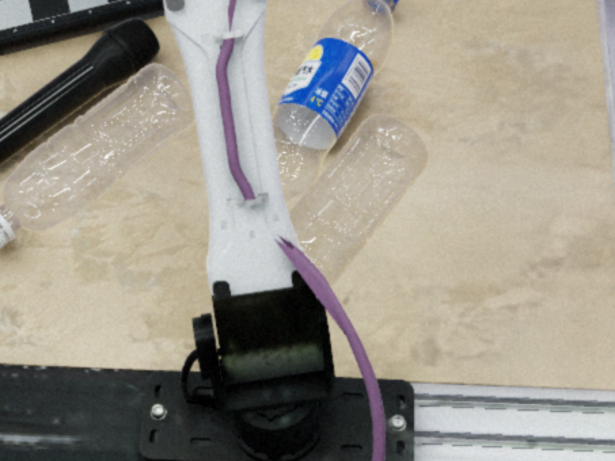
I want to know how far the spot at pixel (266, 33) is from the camera. I need it in millimeters.
=> It's roughly 1111 millimeters from the lens.
Estimate the real-world distance between the spot at pixel (501, 41) and the black microphone at (137, 46). I need it in millimeters.
=> ~324 millimeters
depth of the spot at pixel (124, 266)
I need it in millimeters.
=> I'd say 991 millimeters.
I want to know how far the spot at pixel (501, 41) is from the camera. I need it in millimeters.
=> It's about 1097 millimeters away.
Report the depth value at the spot at pixel (78, 404). I need it in millimeters.
=> Roughly 925 millimeters from the viewpoint.
